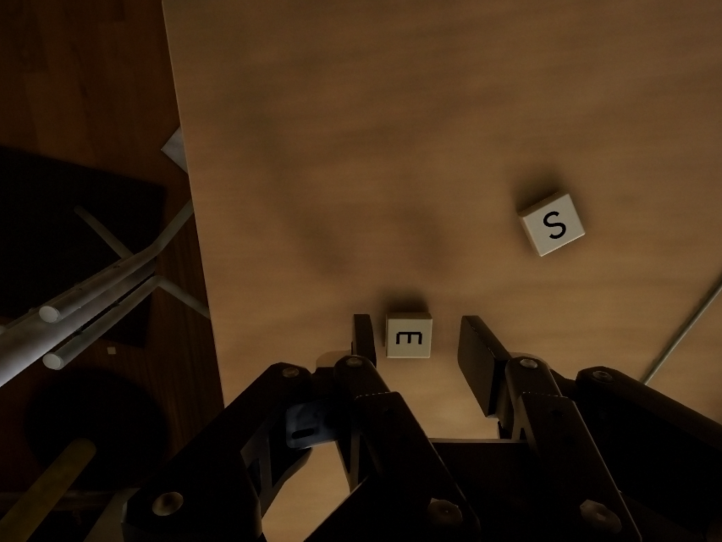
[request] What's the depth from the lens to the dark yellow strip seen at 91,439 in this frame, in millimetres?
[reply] About 992mm.
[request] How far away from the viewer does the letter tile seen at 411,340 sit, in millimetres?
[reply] Roughly 180mm.
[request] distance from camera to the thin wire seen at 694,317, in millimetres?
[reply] 186mm from the camera.
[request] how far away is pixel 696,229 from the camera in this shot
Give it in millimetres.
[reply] Estimated at 176mm.
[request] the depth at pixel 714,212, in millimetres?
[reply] I'd estimate 174mm.
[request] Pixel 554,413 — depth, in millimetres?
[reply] About 97mm from the camera.
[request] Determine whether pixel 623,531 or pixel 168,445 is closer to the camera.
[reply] Pixel 623,531, it seems.
